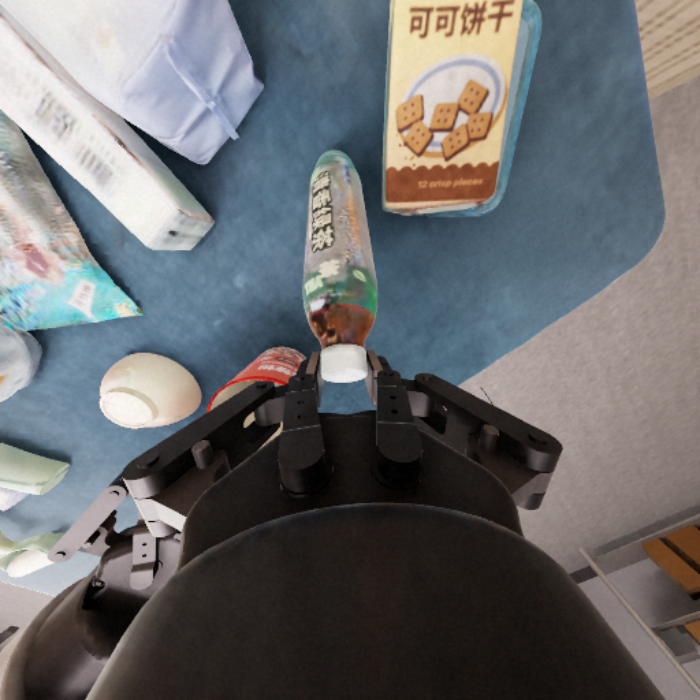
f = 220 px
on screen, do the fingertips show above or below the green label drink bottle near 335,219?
The fingertips appear below the green label drink bottle near 335,219 in the image.

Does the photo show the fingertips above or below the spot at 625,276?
In the photo, the fingertips are below the spot at 625,276.

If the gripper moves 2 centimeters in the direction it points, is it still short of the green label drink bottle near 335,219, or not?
yes

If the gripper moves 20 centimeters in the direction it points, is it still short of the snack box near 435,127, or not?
no

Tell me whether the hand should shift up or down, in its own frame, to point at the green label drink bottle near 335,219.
The gripper should go up.

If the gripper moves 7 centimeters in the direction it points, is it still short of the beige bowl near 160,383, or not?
yes

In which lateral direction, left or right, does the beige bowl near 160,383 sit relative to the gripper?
Confirmed: left.

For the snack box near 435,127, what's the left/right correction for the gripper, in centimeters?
8 centimeters to the right, approximately.

